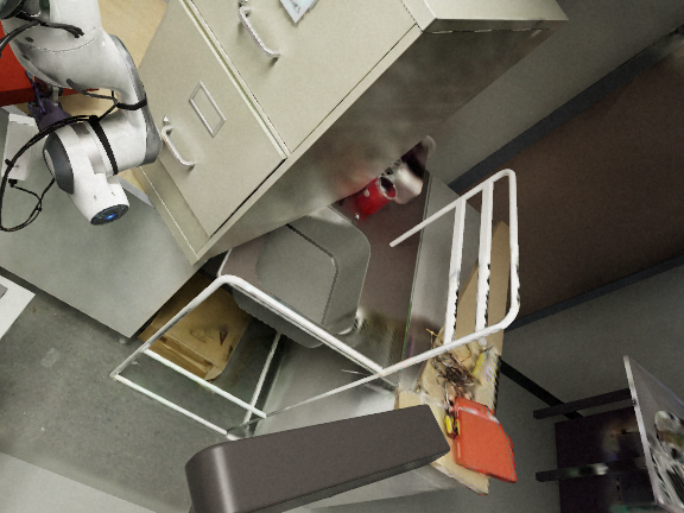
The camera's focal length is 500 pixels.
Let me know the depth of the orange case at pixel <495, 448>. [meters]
About 1.48 m.
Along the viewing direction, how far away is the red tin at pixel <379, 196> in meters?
About 1.59 m.
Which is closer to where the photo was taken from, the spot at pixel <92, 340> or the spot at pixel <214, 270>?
The spot at pixel <92, 340>.
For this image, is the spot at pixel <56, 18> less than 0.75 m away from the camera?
Yep.
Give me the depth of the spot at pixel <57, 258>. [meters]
About 1.49 m.
